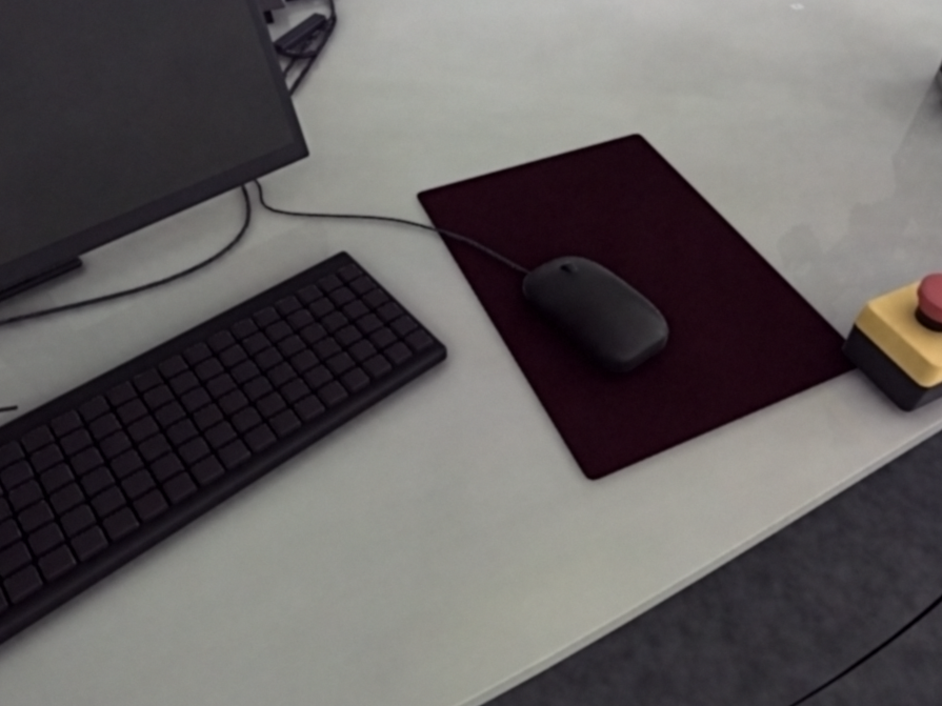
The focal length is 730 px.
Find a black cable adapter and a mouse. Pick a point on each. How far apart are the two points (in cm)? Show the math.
Black cable adapter: pixel (287, 40), depth ≈ 89.7 cm
Mouse: pixel (575, 305), depth ≈ 56.7 cm
Offset in the image plane ≈ 45.8 cm
Depth offset = 89.7 − 56.7 = 33.0 cm
Straight-line distance = √(offset in the image plane² + depth offset²) = √(45.8² + 33.0²) = 56.5 cm
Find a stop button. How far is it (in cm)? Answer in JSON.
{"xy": [917, 320], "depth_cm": 53.1}
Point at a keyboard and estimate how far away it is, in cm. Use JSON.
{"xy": [244, 390], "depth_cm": 53.2}
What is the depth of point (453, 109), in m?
0.825
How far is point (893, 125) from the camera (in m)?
0.816
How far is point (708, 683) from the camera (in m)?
1.097
